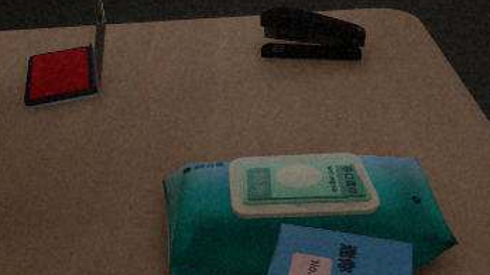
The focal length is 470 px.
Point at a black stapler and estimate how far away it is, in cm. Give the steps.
Position in the image: (336, 33)
Edges: (264, 32), (365, 35)
Size in the image = sqrt((365 - 264)**2 + (35 - 32)**2) = 101 px
True size ~ 11.6 cm
Distance from the camera = focal length * true size / size in the image = 470 * 11.6 / 101 = 54.0 cm
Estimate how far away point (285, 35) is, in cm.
56.3
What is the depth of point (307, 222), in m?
0.311
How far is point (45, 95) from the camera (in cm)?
53.8
